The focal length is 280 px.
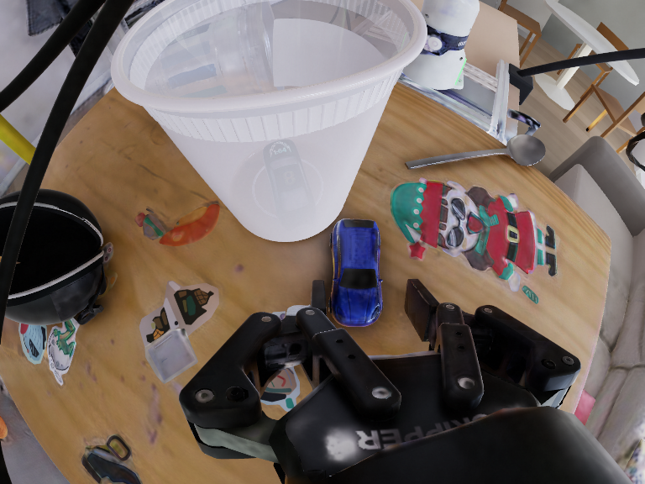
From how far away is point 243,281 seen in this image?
7.15 inches

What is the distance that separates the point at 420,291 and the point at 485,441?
119 millimetres

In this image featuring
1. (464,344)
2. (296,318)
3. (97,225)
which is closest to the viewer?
(464,344)

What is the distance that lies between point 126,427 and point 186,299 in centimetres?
11.4

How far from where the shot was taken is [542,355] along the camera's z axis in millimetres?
77

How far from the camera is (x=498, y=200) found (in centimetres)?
21.0

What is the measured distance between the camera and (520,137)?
22.7cm

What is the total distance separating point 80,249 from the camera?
0.588 ft

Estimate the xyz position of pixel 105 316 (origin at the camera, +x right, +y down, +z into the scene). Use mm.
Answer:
(-165, 57, 167)

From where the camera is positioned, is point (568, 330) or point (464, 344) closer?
point (464, 344)

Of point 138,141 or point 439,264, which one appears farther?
point 138,141

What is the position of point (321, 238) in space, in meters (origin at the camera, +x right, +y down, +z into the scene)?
(-0.001, -0.003, 0.193)

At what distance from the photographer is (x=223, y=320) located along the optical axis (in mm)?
172

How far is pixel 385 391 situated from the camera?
6.6 centimetres

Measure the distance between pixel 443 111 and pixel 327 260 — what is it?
19.1cm

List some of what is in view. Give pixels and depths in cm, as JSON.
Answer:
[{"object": "translucent tub", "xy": [279, 136], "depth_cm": 7.6}, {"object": "spoon", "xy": [528, 145], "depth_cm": 22.5}]

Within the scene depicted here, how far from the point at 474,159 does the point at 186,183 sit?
24.8 cm

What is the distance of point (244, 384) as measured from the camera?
2.90 inches
